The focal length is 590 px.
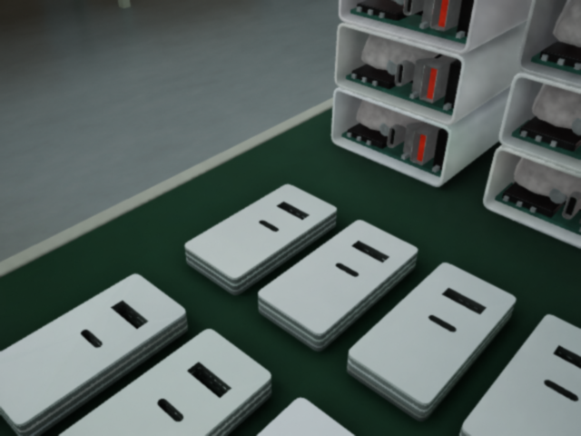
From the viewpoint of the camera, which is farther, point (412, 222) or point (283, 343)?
point (412, 222)

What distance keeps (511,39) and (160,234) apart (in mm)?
144

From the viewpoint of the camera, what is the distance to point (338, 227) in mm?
203

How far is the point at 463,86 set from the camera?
0.653 feet

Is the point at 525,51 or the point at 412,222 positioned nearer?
the point at 525,51

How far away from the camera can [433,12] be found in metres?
0.195

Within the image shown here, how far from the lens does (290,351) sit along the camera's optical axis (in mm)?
158

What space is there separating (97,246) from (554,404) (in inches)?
5.55

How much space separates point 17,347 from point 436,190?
15.1 centimetres

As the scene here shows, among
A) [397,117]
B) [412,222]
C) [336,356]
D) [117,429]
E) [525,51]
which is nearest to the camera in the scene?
[117,429]

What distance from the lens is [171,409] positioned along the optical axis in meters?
0.137

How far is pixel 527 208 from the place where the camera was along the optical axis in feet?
0.676

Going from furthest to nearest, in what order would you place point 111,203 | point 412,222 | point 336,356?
point 111,203 → point 412,222 → point 336,356

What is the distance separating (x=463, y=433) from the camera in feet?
0.431

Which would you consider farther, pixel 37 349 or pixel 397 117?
pixel 397 117

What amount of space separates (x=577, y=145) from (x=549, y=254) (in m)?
0.036

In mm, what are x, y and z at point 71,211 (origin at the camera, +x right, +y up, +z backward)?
(-551, 17, -1479)

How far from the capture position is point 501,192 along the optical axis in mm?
214

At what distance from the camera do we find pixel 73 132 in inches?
71.58

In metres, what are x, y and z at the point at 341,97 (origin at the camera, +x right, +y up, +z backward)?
(0.021, 0.049, -0.241)

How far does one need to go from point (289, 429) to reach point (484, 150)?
0.507 ft

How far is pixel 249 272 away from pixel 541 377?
3.26 inches

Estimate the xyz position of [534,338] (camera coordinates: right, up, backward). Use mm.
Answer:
(63, -31, -153)
